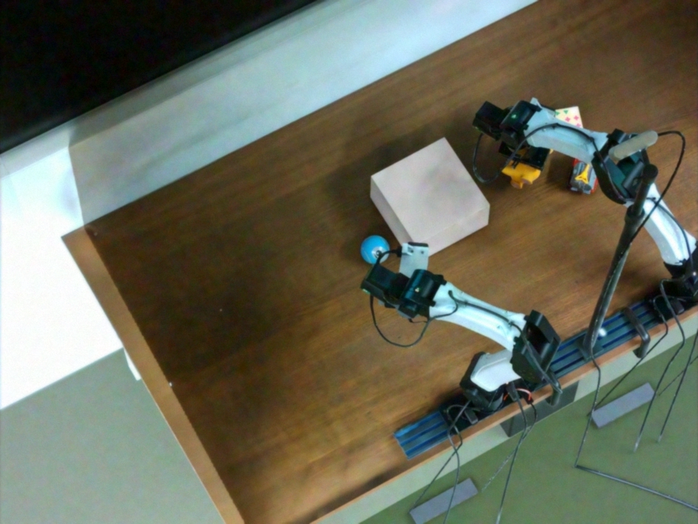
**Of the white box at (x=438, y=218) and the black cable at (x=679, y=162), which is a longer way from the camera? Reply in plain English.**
The farther one is the white box.

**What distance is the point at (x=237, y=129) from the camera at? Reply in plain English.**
Approximately 15.0 feet.

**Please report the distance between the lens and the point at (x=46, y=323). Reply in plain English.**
Close to 16.1 feet.

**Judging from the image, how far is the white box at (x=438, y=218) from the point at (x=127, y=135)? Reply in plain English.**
Straight line: 2.2 feet.

